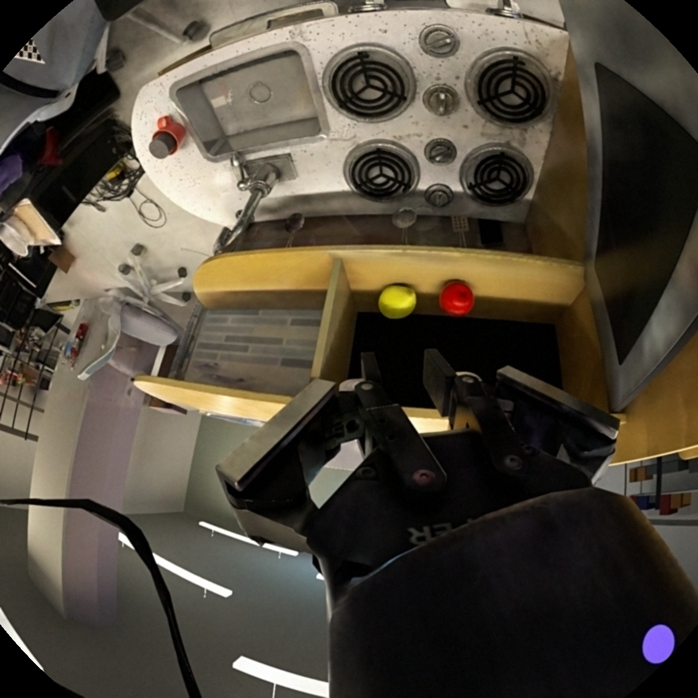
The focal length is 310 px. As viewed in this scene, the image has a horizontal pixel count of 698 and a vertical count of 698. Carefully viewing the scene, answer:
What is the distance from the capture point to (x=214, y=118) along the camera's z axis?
1.405 feet

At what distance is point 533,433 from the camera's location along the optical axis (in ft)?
0.34

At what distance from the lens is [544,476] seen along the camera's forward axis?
6.9 centimetres

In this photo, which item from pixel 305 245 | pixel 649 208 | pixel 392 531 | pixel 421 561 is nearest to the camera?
pixel 421 561

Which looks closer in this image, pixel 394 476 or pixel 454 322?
pixel 394 476

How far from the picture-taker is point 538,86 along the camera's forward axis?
0.25m

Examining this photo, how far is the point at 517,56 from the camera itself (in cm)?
22.0

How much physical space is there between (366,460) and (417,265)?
286mm

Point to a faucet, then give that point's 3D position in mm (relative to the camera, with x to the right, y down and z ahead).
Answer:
[230,239], at (-178, -165, 417)

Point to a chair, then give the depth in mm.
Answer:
(158, 330), 1667 mm

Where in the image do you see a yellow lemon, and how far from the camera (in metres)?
[392,296], 0.359 metres

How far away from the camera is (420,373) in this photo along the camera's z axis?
397 millimetres

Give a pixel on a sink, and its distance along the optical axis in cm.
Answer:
(217, 114), 42.7 cm

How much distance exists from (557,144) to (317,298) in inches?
17.31

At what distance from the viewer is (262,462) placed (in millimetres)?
77

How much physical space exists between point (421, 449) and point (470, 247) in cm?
51.2

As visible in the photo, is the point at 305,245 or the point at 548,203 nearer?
the point at 548,203

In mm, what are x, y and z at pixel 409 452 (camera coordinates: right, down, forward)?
(16, 27, 77)

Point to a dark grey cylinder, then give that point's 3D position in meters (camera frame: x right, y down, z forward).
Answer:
(157, 148), at (-0.324, -0.340, 0.369)

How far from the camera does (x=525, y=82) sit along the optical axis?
0.25 m

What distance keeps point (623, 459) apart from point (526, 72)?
468 mm

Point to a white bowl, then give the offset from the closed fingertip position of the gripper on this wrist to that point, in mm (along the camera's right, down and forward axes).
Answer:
(24,236), offset (-1180, -406, 420)

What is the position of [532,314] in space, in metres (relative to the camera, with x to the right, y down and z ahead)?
(0.260, -0.048, 0.379)
